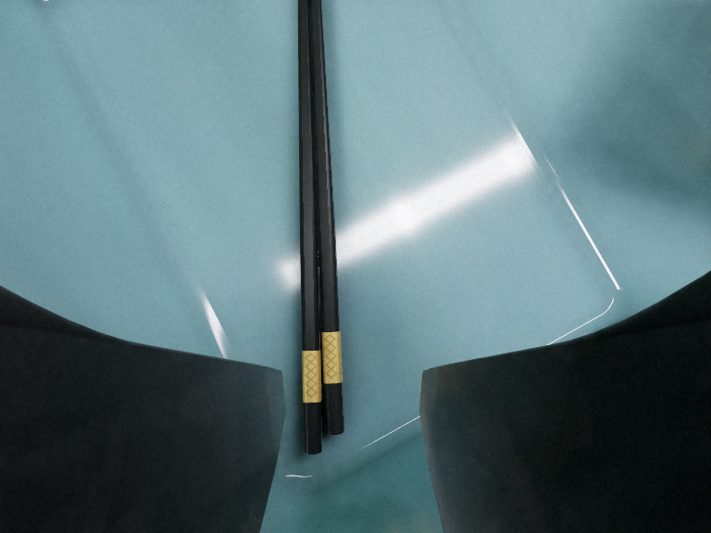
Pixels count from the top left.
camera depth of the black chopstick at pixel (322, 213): 7.4 inches
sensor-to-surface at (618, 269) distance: 7.5 inches
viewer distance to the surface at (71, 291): 5.4 inches
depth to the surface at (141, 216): 7.4 inches
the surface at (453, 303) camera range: 7.6 inches
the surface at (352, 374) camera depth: 7.5 inches
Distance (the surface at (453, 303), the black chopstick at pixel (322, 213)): 2.6 inches
